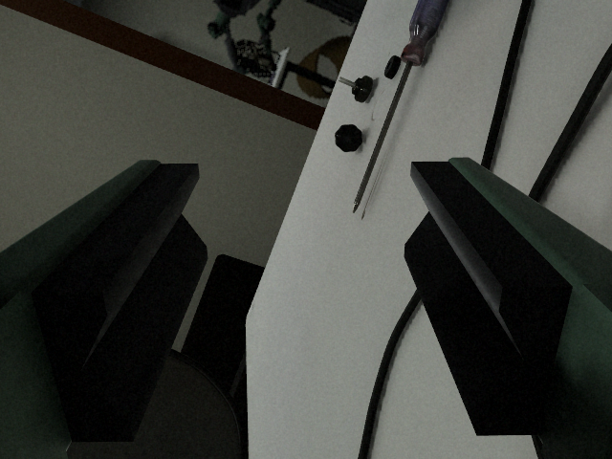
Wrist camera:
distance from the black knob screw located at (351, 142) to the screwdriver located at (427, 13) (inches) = 5.3
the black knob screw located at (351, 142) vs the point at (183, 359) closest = black knob screw located at (351, 142)
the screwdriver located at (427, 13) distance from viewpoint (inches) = 14.0
